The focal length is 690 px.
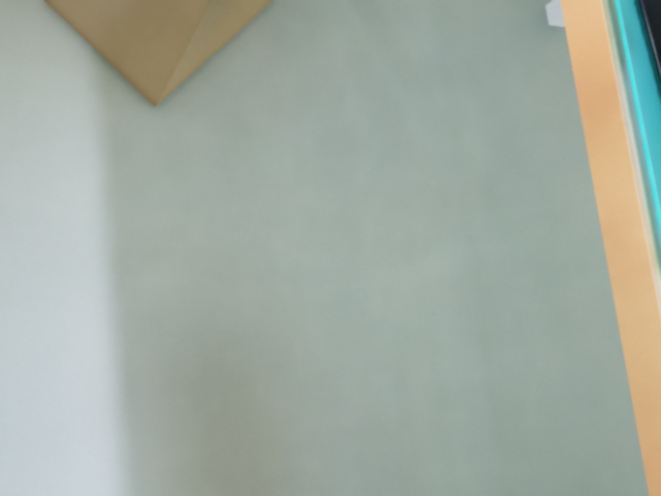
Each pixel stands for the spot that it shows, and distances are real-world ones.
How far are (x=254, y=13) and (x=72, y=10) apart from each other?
10.05 inches

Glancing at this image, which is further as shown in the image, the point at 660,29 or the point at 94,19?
the point at 94,19

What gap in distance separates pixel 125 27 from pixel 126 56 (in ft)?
0.19

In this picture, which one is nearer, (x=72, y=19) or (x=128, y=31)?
(x=128, y=31)

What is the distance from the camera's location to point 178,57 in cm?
81.5

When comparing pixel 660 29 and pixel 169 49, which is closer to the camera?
pixel 660 29

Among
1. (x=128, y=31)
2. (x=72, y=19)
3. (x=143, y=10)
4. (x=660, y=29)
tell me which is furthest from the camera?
(x=72, y=19)

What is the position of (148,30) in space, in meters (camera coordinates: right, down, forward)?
(-0.213, -0.254, 0.810)

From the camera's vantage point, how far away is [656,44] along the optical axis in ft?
0.89

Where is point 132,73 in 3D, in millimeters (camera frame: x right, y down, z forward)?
(-261, -230, 916)

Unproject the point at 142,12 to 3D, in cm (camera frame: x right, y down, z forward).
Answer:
(-21.5, -26.7, 79.0)

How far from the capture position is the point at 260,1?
38.09 inches

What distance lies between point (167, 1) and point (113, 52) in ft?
0.64

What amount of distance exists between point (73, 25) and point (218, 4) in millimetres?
280

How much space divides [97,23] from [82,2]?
0.03 metres

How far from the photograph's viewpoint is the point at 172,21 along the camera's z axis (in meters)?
0.76

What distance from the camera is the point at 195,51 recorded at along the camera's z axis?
857 mm

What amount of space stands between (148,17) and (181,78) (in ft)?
0.48

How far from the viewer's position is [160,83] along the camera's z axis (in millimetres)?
888

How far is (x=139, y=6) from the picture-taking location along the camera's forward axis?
78.3 centimetres

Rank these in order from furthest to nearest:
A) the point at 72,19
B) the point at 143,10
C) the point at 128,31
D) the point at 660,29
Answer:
the point at 72,19
the point at 128,31
the point at 143,10
the point at 660,29

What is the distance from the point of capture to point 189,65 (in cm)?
90.6

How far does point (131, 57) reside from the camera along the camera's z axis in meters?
0.88
